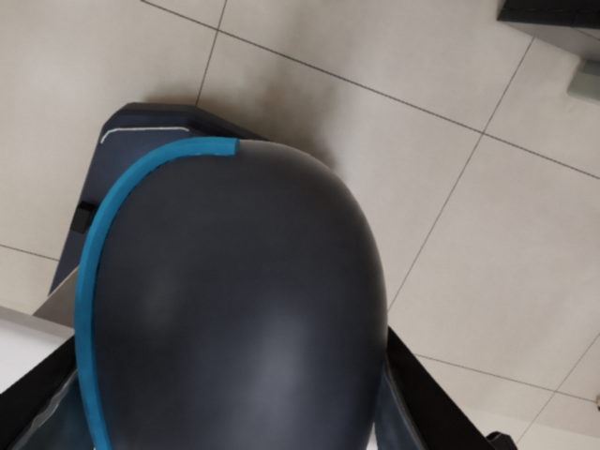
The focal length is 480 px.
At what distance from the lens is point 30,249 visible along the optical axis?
3.596ft

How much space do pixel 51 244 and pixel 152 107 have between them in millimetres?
446

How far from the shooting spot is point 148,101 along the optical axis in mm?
977

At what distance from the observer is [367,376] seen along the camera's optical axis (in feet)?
0.286

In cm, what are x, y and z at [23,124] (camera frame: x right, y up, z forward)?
(-56.3, 20.6, 97.8)

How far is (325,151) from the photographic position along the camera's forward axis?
105.0cm

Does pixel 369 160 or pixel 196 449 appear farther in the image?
pixel 369 160

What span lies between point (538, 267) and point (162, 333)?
4.312ft

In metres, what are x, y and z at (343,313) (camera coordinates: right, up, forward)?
(0.007, -0.014, 0.078)

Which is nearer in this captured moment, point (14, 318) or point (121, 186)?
point (121, 186)

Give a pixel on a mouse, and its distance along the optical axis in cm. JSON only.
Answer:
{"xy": [171, 300], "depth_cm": 7.2}

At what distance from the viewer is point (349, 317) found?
0.079 metres

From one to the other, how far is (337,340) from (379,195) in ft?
3.426

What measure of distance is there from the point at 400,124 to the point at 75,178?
2.337 ft

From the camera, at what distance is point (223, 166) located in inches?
3.03

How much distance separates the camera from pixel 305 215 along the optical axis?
75 mm

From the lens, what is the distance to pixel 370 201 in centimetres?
110.9

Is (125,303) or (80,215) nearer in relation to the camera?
(125,303)
